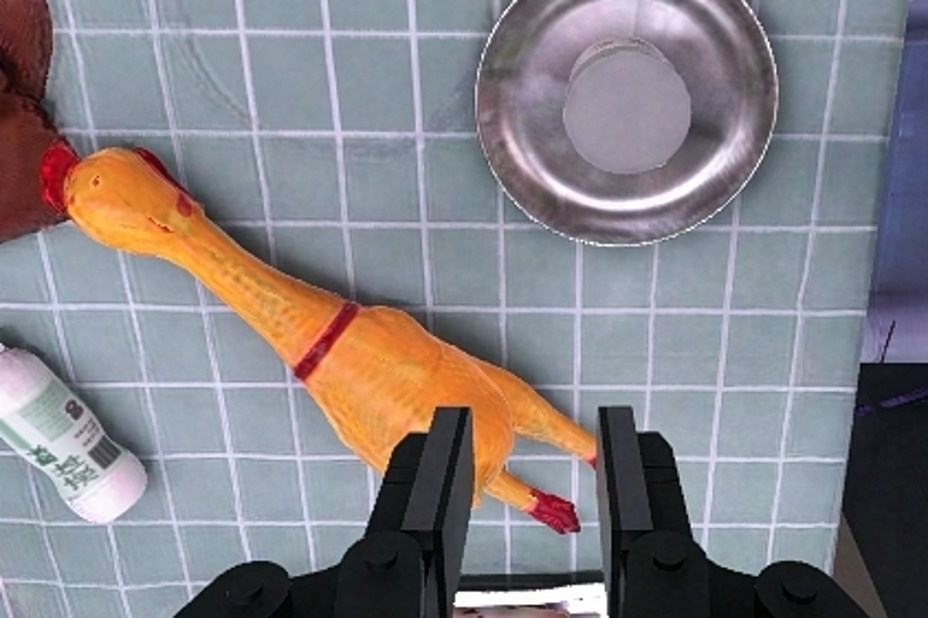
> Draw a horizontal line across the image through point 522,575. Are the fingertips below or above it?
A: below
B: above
B
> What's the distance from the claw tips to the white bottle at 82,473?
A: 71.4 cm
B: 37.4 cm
B
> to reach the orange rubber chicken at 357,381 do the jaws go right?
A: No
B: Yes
A
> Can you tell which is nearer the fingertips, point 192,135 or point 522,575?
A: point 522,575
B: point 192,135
B
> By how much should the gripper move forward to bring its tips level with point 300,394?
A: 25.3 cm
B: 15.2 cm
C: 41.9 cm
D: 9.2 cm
A
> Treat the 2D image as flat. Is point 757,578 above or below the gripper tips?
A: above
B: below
B
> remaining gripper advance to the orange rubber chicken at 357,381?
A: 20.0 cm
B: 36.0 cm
A
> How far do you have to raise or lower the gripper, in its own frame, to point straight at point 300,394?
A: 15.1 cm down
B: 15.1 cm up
A
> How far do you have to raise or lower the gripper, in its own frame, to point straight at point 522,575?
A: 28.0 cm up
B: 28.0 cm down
B
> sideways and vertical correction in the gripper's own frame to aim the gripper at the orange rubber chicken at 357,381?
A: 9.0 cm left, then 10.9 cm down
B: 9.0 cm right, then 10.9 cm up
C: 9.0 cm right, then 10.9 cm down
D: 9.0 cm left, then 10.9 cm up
A
